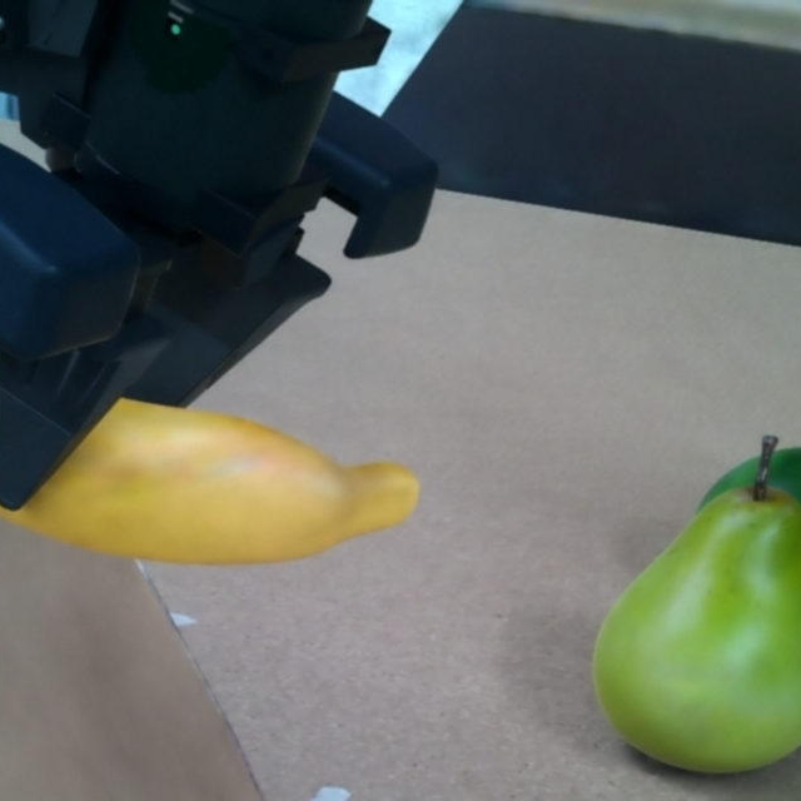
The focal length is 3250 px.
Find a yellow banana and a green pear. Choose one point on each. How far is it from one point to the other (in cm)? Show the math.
Yellow banana: pixel (142, 456), depth ≈ 80.0 cm
Green pear: pixel (749, 561), depth ≈ 100.6 cm
Offset in the image plane ≈ 17.8 cm
Depth offset = 100.6 − 80.0 = 20.6 cm
Straight-line distance = √(offset in the image plane² + depth offset²) = √(17.8² + 20.6²) = 27.2 cm
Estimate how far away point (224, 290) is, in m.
0.824
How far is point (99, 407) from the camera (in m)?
0.782
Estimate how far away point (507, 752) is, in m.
1.034
